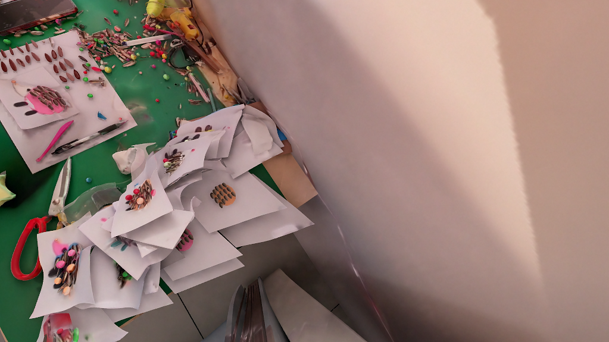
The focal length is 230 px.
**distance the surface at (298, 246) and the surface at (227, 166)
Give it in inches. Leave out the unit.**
34.6

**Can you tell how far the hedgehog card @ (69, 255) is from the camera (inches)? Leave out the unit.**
15.7

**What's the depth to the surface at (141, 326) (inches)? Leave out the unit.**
40.4

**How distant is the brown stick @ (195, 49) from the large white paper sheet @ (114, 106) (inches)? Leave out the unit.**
9.6

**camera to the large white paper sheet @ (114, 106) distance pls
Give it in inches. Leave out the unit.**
21.0

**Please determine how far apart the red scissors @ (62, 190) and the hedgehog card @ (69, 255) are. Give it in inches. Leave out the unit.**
5.7

